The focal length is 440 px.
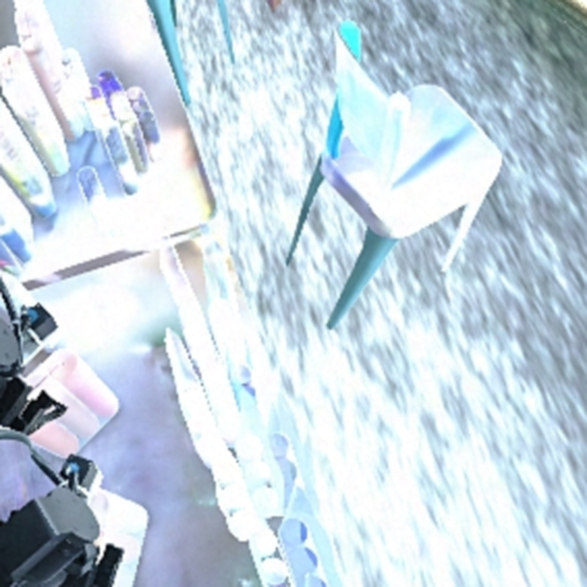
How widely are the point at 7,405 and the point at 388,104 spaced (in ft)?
2.877

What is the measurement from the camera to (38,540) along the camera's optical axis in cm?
25.8

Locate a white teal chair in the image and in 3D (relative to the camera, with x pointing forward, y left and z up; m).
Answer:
(432, 160), at (1.435, -0.337, 0.311)

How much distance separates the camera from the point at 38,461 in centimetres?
36.7

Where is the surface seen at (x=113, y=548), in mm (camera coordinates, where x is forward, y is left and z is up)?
(388, 191, -272)

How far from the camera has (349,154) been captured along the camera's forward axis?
4.781 ft

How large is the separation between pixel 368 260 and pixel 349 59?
52.1cm

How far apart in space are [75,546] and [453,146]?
1405mm

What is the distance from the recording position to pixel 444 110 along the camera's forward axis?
4.925ft

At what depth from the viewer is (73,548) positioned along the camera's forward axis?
281mm

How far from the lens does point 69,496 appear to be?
31.6cm

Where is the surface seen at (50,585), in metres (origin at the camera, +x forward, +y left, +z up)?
(0.322, 0.227, -0.275)

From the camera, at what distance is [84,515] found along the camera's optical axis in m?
0.312

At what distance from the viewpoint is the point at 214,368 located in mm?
680
